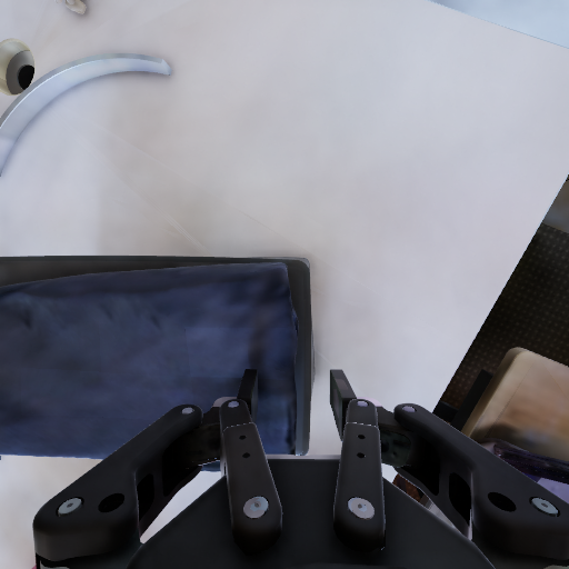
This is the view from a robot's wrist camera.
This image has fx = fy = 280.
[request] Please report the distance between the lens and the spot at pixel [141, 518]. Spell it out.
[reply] Three inches.
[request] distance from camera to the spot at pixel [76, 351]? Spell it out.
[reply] Seven inches.
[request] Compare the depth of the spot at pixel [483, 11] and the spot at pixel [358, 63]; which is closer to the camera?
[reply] The spot at pixel [358, 63].
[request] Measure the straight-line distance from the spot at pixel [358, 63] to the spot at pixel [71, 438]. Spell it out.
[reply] Seventeen inches.
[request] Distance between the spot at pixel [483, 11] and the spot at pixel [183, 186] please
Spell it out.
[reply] Twenty-three inches.
